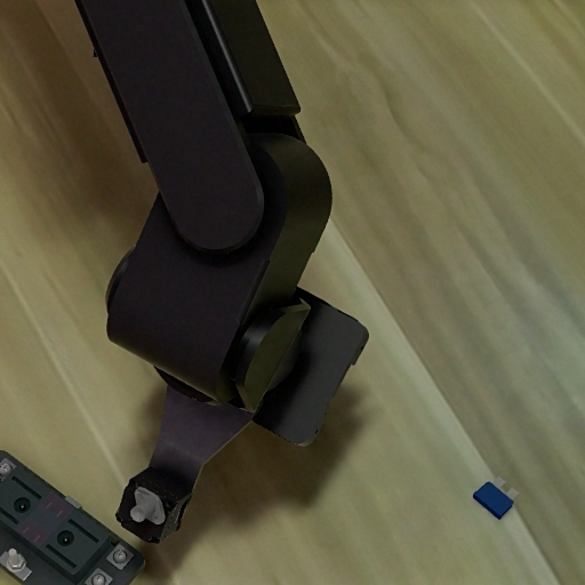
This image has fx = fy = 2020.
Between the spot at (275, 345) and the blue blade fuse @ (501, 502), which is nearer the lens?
The spot at (275, 345).
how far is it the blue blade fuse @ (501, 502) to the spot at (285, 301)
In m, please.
Roughly 0.201 m.
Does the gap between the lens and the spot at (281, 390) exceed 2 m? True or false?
False.
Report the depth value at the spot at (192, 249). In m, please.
Roughly 0.853 m.
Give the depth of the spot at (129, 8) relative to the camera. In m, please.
Roughly 0.841 m.
